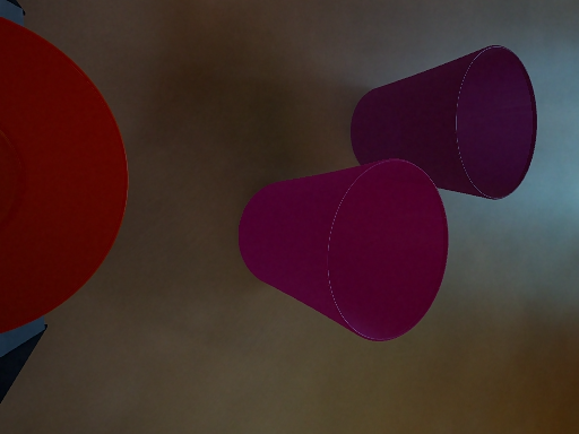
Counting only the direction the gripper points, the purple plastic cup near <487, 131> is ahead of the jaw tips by 16 cm.
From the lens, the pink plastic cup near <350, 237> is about 28 cm away.
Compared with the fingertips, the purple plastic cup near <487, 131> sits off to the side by 20 cm right.
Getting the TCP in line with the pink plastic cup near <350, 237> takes 12 cm right and 4 cm down.
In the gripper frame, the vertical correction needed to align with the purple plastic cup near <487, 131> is 2 cm up.
